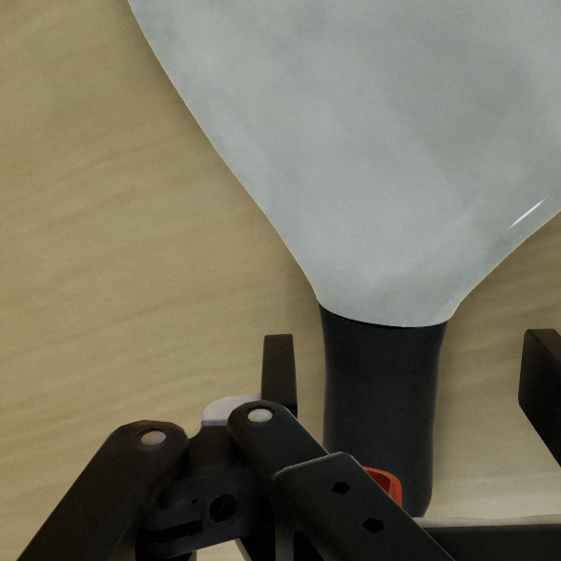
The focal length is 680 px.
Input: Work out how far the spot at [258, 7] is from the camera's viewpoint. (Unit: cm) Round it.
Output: about 14 cm
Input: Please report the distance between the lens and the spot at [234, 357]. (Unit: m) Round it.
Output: about 0.24 m
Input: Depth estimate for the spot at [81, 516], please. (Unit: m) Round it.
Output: about 0.10 m
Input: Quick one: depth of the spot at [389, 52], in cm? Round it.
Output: about 13 cm
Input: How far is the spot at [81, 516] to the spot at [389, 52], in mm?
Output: about 101 mm
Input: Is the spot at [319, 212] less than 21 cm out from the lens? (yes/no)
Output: yes
